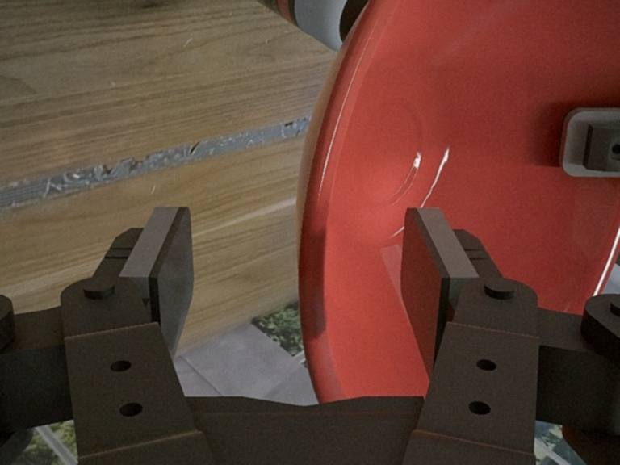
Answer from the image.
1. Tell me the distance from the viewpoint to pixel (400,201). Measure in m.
about 0.233 m
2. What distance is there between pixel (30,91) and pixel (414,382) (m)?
about 0.369 m
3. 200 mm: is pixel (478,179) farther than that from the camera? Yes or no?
yes
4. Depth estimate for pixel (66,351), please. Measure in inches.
about 3.5 in
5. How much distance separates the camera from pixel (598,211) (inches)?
about 9.8 in
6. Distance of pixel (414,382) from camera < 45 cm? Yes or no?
yes
